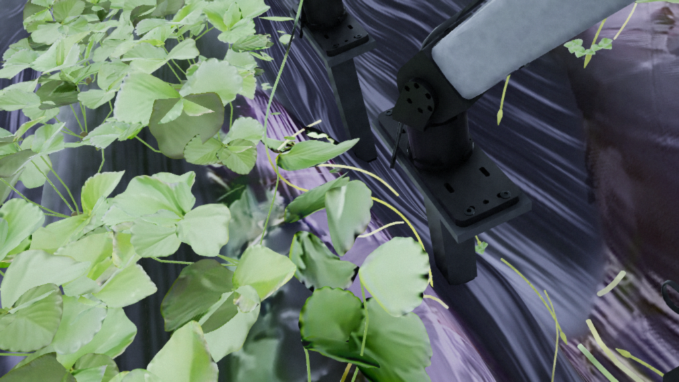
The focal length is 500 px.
What's the z-distance of the runner located at [596, 334] from the camera? 72.4 centimetres
What's the z-distance of the spot at [593, 14] from the camera? 29.4 centimetres
What's the z-distance of the spot at [447, 259] from the camera? 63.7 centimetres
What's the z-distance of the spot at [504, 44] from the camera? 35.4 centimetres
What's the z-distance of the spot at [496, 74] from the camera? 37.6 centimetres
What's the z-distance of the spot at [493, 184] from the camera? 48.5 centimetres
